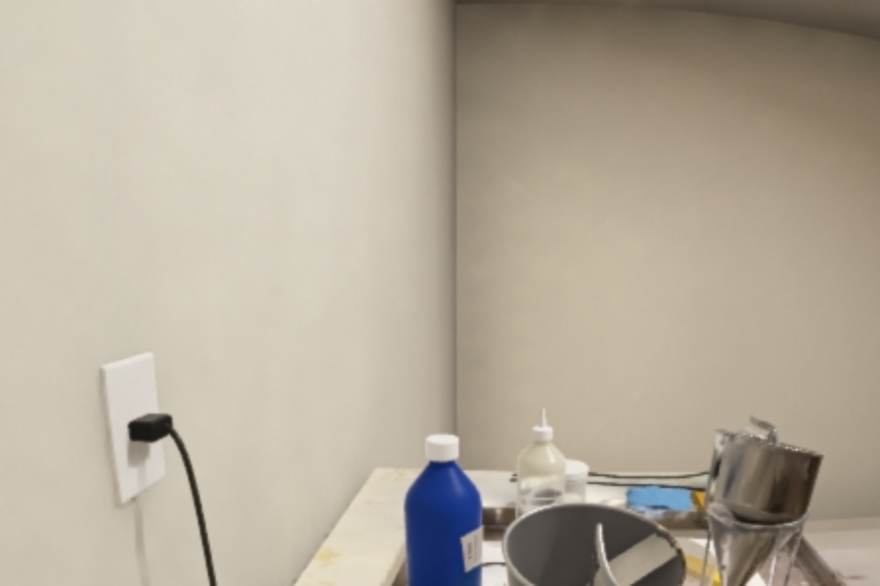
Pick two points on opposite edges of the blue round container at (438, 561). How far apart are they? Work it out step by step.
True span ≈ 9.0 cm
Opposite edges: (403, 528), (481, 528)
Span in pixels = 481 − 403 = 78 px
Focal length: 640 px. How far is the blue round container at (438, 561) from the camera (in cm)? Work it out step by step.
Distance from the camera = focal length × true span / span in pixels = 640 × 9.0 / 78 = 73.8 cm
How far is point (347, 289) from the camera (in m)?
1.17
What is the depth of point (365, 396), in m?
1.32
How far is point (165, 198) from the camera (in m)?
0.53
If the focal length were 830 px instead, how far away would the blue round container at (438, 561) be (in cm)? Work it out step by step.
Distance from the camera = focal length × true span / span in pixels = 830 × 9.0 / 78 = 95.8 cm
